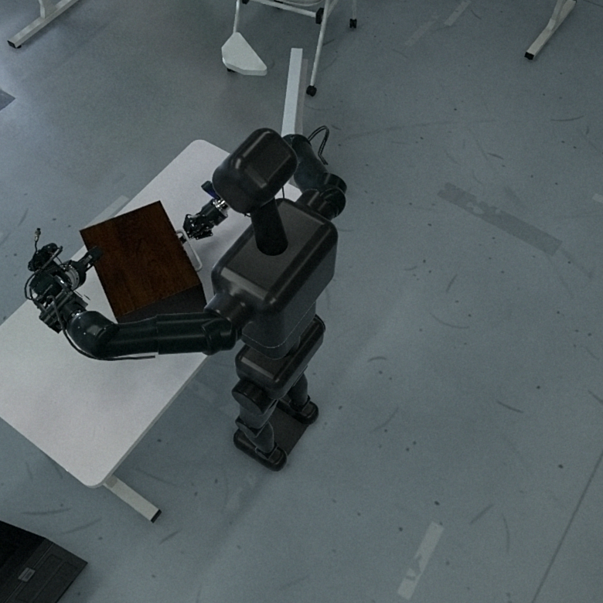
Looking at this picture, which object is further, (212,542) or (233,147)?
(233,147)

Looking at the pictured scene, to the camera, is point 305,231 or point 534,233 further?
point 534,233

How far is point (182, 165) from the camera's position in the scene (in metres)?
2.328

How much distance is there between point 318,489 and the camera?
246.4 cm

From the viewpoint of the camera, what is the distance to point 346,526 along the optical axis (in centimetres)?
239.3

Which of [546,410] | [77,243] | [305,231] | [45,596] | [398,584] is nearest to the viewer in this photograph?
[305,231]

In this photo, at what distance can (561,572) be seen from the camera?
7.562 ft

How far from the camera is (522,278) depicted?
2963 millimetres

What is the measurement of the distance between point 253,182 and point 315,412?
4.820 ft

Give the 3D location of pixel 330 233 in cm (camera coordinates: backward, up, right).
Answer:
(-152.9, 16.1, 6.8)

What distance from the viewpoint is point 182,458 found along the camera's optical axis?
8.300ft

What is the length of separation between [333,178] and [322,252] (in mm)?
223

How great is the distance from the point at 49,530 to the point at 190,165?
1.454 meters

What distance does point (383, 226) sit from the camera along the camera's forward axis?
10.243ft

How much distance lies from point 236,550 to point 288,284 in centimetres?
132.5

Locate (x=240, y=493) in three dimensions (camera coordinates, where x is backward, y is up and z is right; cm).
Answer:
(-245.8, -73.7, -23.6)

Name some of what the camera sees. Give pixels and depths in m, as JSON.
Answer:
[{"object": "white bar", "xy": [292, 120], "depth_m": 2.778}]

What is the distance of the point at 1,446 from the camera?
2.560 metres
